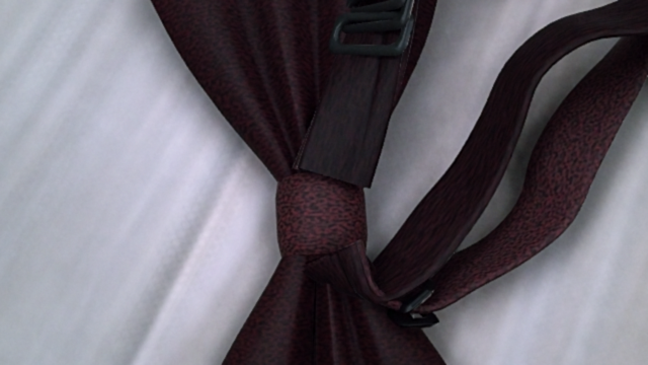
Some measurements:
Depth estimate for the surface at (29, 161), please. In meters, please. 0.127 meters
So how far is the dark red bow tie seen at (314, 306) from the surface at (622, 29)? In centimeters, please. 6.4 centimeters
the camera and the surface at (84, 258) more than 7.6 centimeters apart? Yes
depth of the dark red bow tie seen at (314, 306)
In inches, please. 4.5 inches
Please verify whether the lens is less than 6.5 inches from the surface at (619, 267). Yes
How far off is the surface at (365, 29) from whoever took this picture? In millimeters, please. 111 millimeters
